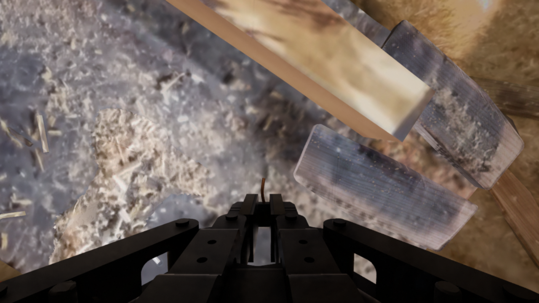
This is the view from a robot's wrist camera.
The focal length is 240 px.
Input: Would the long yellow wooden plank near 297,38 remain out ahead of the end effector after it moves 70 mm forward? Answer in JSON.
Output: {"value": false}
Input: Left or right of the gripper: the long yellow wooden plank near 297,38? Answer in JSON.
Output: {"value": "right"}
